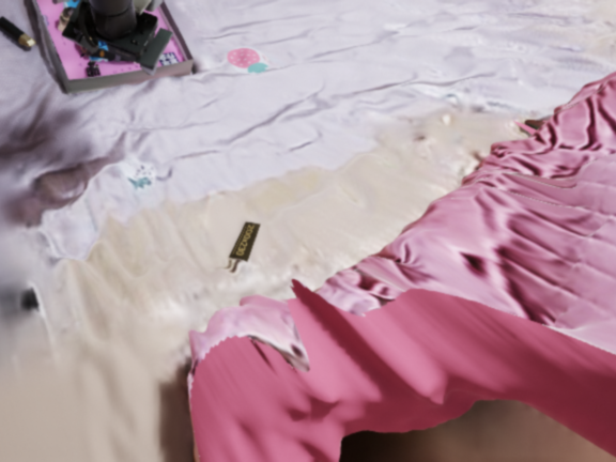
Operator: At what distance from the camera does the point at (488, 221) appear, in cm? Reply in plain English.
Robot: About 133 cm.
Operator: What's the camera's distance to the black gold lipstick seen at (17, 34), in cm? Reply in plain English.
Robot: Maybe 160 cm.
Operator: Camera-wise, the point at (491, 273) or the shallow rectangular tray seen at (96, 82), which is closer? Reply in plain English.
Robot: the point at (491, 273)
